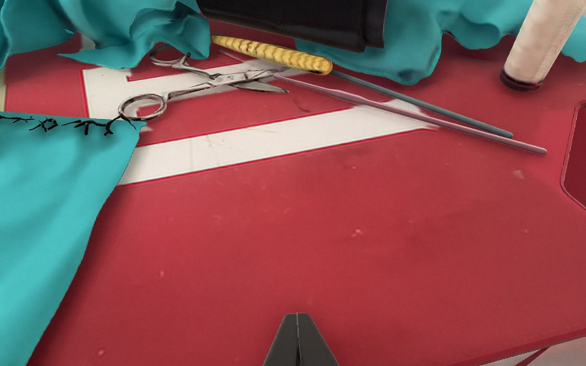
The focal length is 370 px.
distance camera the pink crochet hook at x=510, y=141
0.161 m

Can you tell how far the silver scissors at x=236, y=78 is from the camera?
0.198 m

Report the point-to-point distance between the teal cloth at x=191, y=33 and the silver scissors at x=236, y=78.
0.046 m

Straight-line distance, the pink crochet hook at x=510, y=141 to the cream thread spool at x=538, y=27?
0.051 m

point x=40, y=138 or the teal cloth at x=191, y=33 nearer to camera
point x=40, y=138

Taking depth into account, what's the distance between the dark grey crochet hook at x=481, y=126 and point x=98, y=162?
0.171 m

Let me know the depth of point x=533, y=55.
0.170 m

